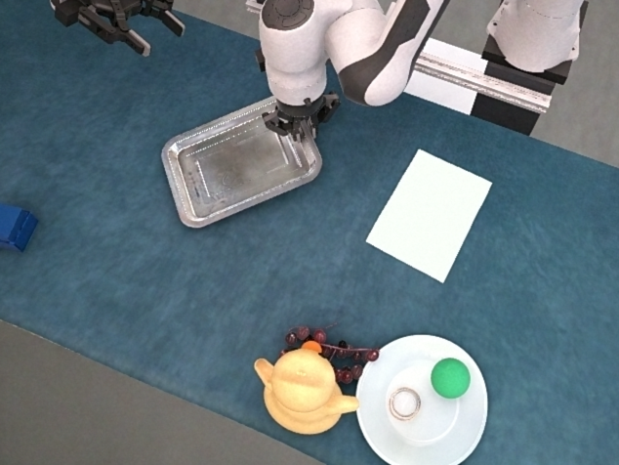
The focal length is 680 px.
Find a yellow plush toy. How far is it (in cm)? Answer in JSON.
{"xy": [318, 398], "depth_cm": 87.1}
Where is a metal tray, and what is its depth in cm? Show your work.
Pixel: (242, 166)
Edges: (171, 189), (310, 131)
Size in pixels = sqrt((310 - 171)^2 + (189 - 131)^2) = 151 px
Actual size ≈ 26.0 cm
Distance from the camera = focal length * actual size / size in pixels = 680 * 26.0 / 151 = 117.1 cm
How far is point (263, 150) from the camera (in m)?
1.194
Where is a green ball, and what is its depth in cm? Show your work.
Pixel: (446, 380)
Edges: (450, 357), (450, 398)
Size in pixels = 398 - 357 = 41 px
Actual size ≈ 5.9 cm
Distance from the camera = focal length * actual size / size in pixels = 680 * 5.9 / 41 = 97.9 cm
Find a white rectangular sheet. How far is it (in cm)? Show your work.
Pixel: (433, 224)
Edges: (392, 195), (467, 232)
Size in pixels = sqrt((467 - 392)^2 + (232 - 195)^2) = 84 px
Actual size ≈ 14.7 cm
Distance from the camera = focal length * actual size / size in pixels = 680 * 14.7 / 84 = 119.0 cm
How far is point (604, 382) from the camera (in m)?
1.080
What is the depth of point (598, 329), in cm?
111.7
